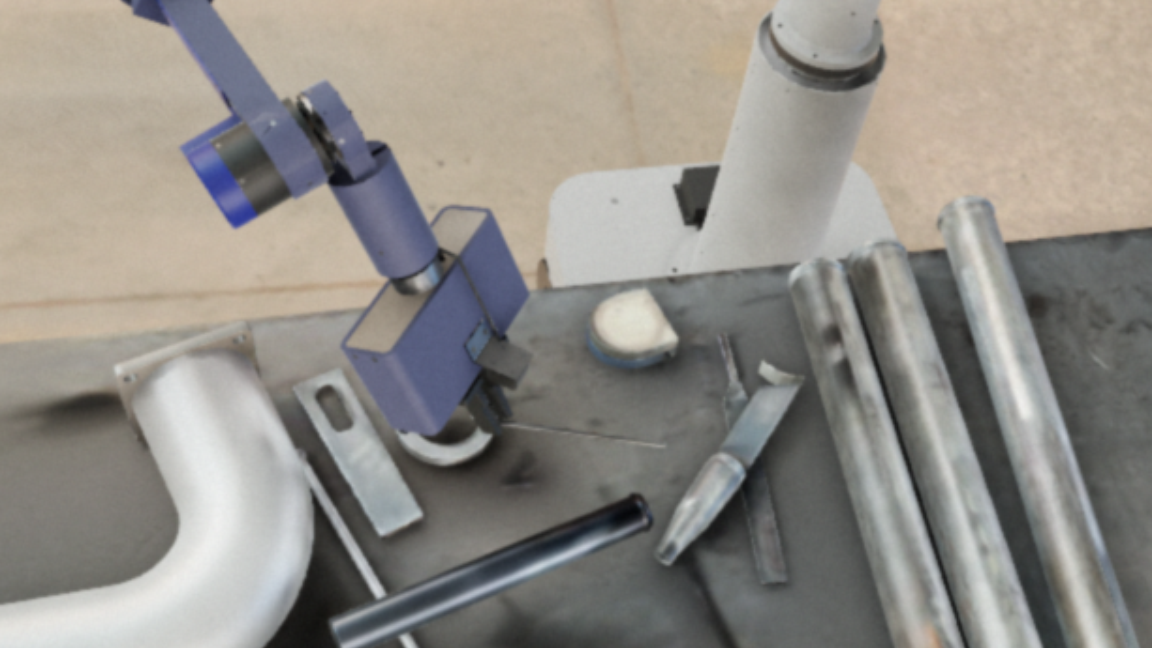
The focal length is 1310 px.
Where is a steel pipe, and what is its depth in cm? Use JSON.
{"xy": [1008, 354], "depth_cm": 118.6}
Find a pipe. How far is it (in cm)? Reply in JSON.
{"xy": [32, 645], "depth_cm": 88.1}
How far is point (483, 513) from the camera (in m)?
1.087
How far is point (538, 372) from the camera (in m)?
1.169
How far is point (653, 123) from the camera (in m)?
2.608
